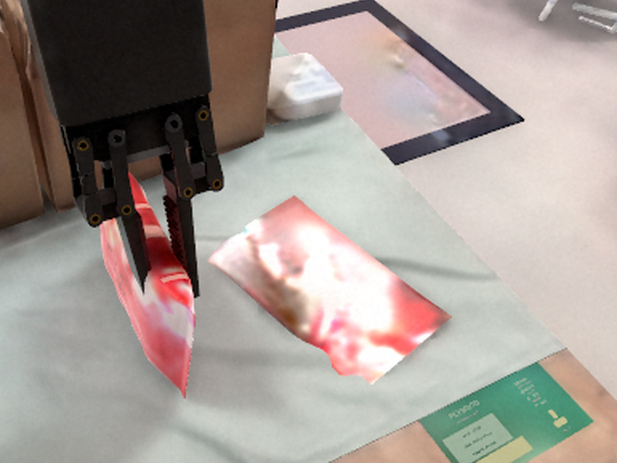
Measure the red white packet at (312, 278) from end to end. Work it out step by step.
True size ≈ 18.1 cm
Endpoints: (245, 225), (406, 354)
Apparent size = sqrt((406 - 245)^2 + (354 - 225)^2) = 206 px
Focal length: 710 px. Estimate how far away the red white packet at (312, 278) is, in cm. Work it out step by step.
Depth = focal length * true size / apparent size = 710 * 18.1 / 206 = 62.4 cm
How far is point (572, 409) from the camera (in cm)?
52.8
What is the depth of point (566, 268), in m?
1.340
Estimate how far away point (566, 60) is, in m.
1.854
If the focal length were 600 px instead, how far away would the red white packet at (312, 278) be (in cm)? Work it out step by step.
Depth = focal length * true size / apparent size = 600 * 18.1 / 206 = 52.7 cm
